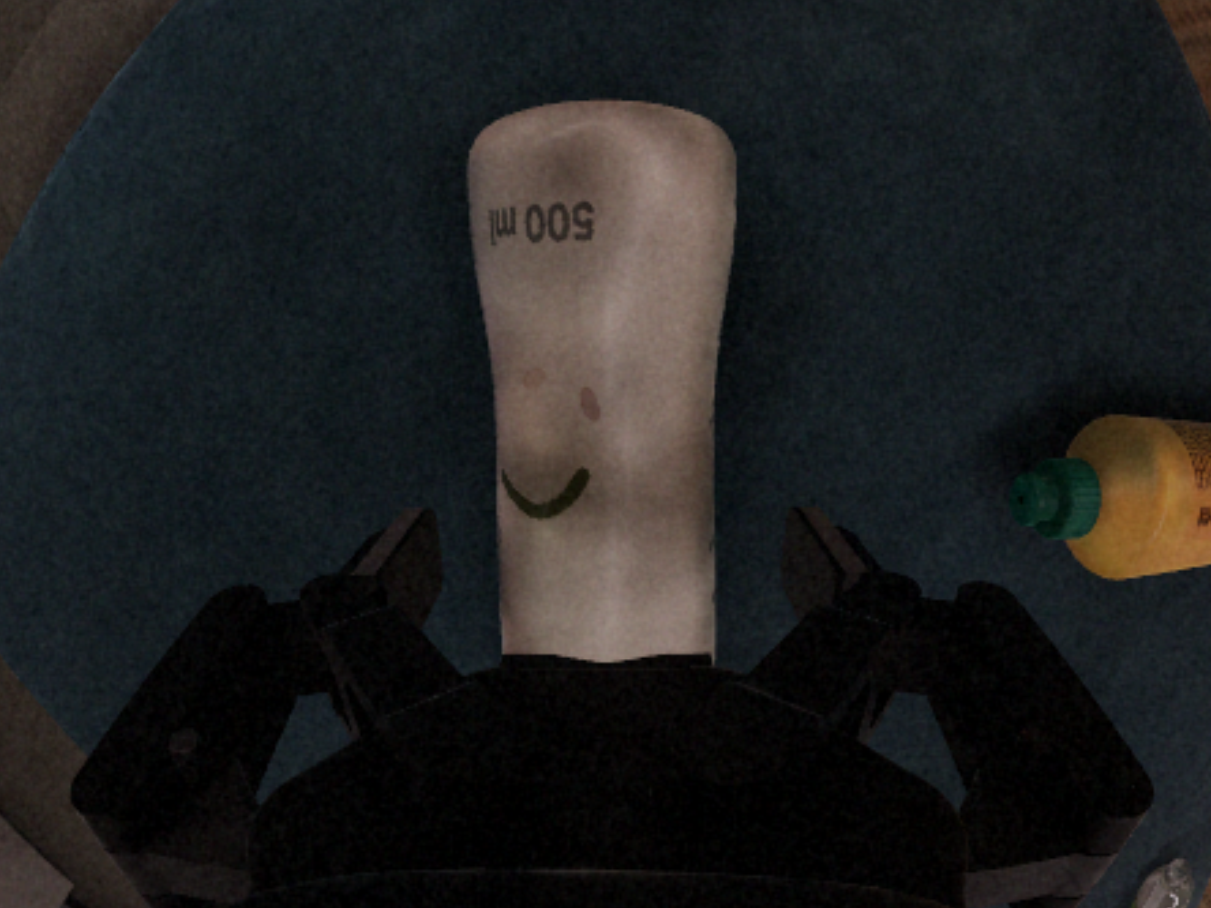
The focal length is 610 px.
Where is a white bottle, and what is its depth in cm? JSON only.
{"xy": [576, 224], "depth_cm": 11.2}
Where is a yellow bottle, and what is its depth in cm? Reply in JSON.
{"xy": [1190, 483], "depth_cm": 14.4}
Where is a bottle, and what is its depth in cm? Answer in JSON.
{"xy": [1179, 887], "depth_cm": 30.1}
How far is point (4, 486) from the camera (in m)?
0.199
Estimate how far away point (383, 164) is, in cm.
16.2
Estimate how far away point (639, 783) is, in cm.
6.3
